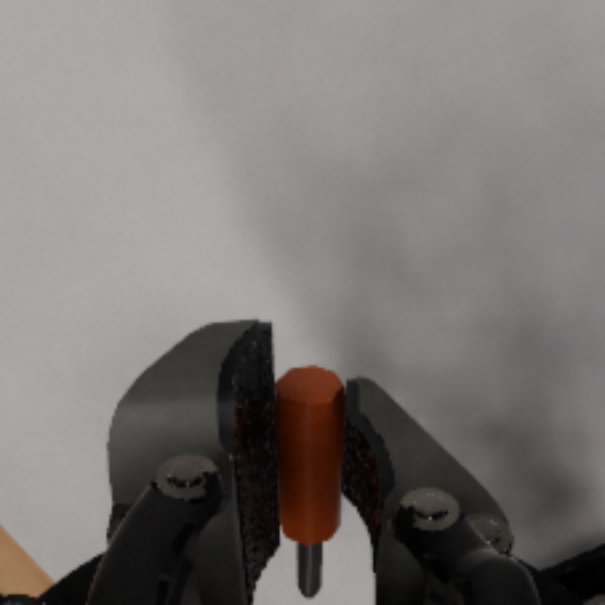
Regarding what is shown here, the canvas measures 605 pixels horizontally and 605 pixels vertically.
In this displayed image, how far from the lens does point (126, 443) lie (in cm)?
10.1

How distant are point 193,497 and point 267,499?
0.155 feet

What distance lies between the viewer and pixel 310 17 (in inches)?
5.97

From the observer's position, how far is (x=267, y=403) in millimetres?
123

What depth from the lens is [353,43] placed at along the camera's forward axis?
0.508 ft

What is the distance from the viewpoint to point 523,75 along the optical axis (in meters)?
0.158

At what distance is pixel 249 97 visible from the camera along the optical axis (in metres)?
0.162

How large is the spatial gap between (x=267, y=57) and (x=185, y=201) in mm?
43

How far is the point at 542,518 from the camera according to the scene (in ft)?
0.772

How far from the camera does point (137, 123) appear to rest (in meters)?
0.165

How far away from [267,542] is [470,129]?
0.110 metres

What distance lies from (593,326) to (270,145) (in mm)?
110

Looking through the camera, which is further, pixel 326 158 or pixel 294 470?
pixel 326 158

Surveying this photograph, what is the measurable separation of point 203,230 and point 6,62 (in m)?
0.069

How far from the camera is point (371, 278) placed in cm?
18.6

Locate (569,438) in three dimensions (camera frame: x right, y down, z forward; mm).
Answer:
(89, 46, 216)

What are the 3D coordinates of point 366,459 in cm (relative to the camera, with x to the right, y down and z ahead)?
(1.2, 2.9, 12.4)

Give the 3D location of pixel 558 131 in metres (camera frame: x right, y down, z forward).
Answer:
(0.066, -0.044, 0.165)

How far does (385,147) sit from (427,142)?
11mm
